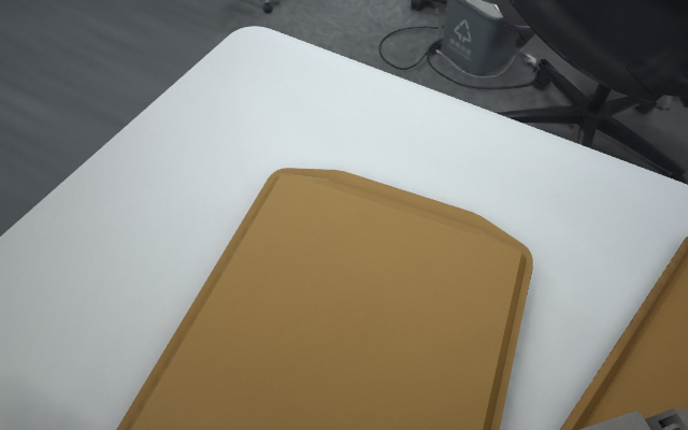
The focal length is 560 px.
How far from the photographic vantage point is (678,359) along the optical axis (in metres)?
0.579

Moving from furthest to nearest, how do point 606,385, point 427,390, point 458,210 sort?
1. point 458,210
2. point 606,385
3. point 427,390

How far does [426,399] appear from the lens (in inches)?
19.70

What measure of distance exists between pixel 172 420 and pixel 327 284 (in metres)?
0.187

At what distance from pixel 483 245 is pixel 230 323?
0.274 m

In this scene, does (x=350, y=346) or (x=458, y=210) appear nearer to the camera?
(x=350, y=346)

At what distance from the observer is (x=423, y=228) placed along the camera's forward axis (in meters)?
0.610

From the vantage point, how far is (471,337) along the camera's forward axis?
0.538 meters

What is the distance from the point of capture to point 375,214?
0.618 metres

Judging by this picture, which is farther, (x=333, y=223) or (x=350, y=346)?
(x=333, y=223)

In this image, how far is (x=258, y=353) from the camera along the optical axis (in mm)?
518

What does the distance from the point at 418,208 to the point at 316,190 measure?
0.398ft

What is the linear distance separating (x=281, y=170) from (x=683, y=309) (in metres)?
0.474

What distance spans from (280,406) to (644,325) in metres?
0.392

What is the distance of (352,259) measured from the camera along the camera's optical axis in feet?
1.911

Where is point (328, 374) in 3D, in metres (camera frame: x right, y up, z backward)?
(-0.014, -0.145, -0.509)

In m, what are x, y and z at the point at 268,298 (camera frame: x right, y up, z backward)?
(-0.074, -0.082, -0.552)

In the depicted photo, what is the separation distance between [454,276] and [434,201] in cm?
12.0

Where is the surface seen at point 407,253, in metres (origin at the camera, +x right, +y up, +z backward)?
(0.067, -0.040, -0.590)

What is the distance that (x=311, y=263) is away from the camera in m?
0.577

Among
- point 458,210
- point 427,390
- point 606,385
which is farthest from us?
point 458,210

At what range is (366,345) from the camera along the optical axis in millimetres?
528

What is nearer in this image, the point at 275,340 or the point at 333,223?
the point at 275,340
